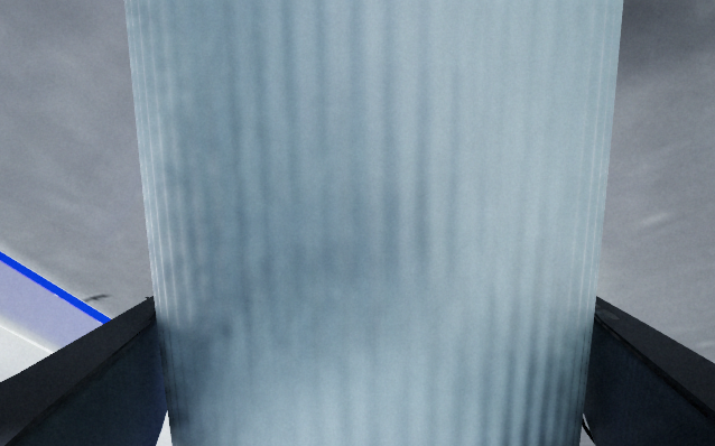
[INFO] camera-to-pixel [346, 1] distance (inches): 3.5
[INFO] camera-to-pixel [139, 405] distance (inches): 4.5
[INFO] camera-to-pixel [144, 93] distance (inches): 4.3
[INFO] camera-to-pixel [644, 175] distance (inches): 9.4
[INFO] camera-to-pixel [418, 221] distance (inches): 3.6
